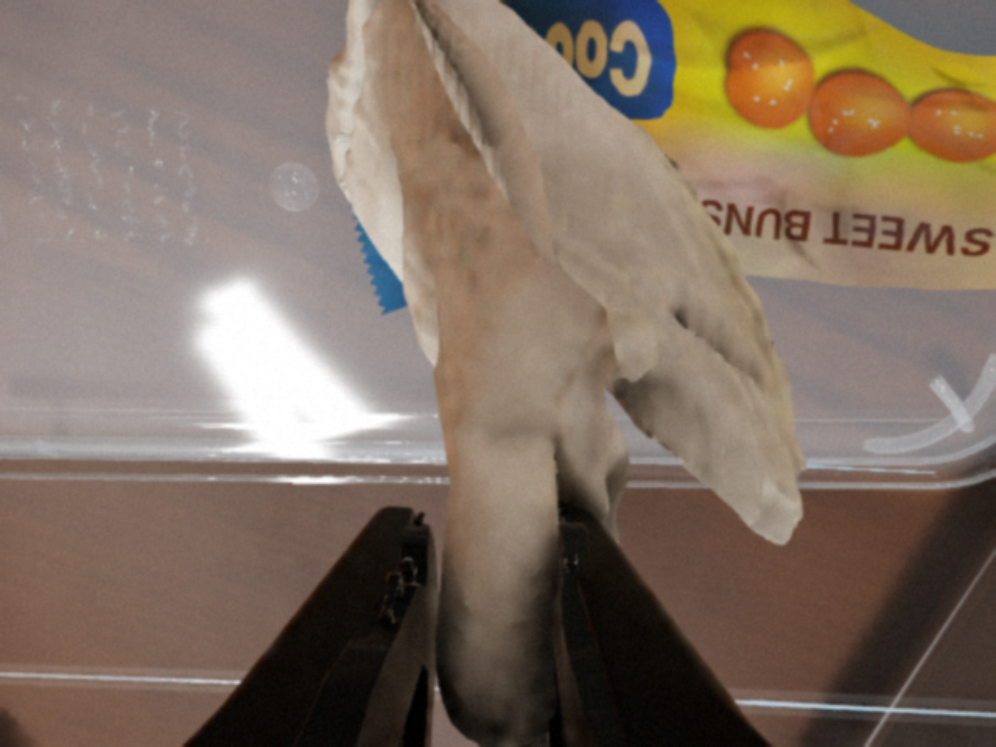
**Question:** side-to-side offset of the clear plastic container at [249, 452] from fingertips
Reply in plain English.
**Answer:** For the fingers to line up with the clear plastic container at [249, 452], the hand should shift 5.1 centimetres to the left.

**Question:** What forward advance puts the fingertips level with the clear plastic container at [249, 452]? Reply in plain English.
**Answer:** To be level with the clear plastic container at [249, 452], the gripper must still advance 9.3 centimetres.

